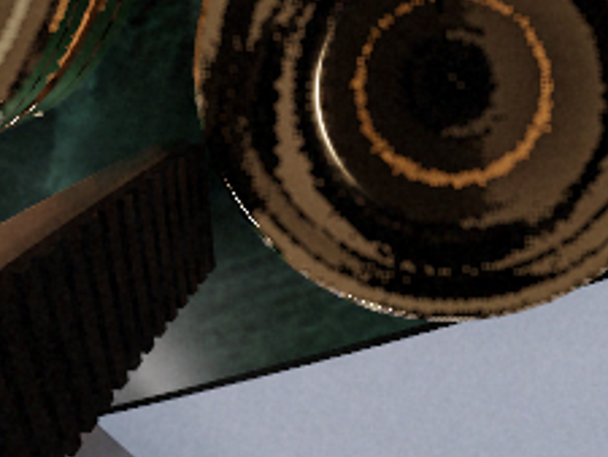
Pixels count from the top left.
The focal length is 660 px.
- depth of the surface at (360, 85)
(Unit: centimetres) Roughly is fine.
- 9 cm
- depth of the surface at (479, 166)
(Unit: centimetres) Roughly is fine.
- 9 cm
- depth of the surface at (328, 196)
(Unit: centimetres) Roughly is fine.
- 10 cm
- depth of the surface at (474, 269)
(Unit: centimetres) Roughly is fine.
- 9 cm
- depth of the surface at (14, 4)
(Unit: centimetres) Roughly is fine.
- 8 cm
- depth of the surface at (363, 166)
(Unit: centimetres) Roughly is fine.
- 9 cm
- For the log: distance between the surface at (533, 287) and the surface at (474, 269) (centimetres)? Roughly is fine.
- 1 cm
- How far off is the surface at (533, 287) from whoever took this picture (centimetres)? Roughly is fine.
- 9 cm
